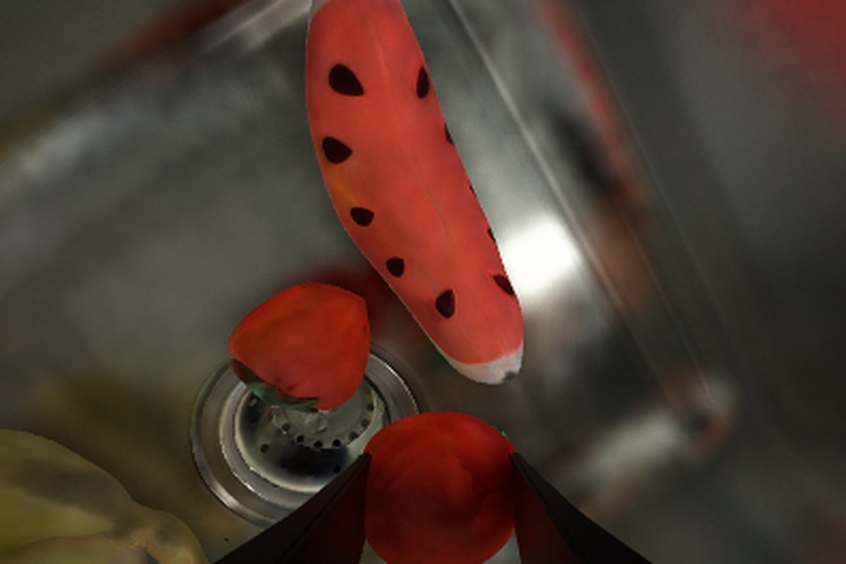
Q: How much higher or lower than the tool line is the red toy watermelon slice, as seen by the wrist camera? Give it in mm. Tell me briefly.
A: Just 83mm up.
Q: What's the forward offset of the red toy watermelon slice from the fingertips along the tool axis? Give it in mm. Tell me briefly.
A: 49mm forward.
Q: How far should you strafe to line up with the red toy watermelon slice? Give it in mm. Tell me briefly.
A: About 9mm to the left.
